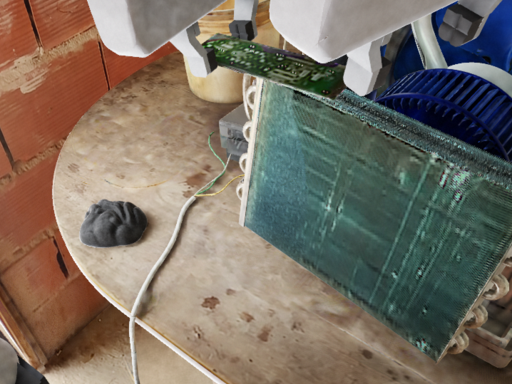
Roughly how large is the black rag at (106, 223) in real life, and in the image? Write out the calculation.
Actual size ≈ 9.5 cm
Edges: (83, 221), (145, 228)
Apparent size = √((145 − 83)² + (228 − 221)²) = 62 px
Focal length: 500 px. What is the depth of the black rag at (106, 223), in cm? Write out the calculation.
Distance = focal length × actual size / apparent size = 500 × 9.5 / 62 = 76.6 cm
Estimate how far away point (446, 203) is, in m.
0.43
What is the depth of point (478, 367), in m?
0.56
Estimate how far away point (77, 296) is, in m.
1.53
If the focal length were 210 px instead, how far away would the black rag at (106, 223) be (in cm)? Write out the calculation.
Distance = focal length × actual size / apparent size = 210 × 9.5 / 62 = 32.2 cm
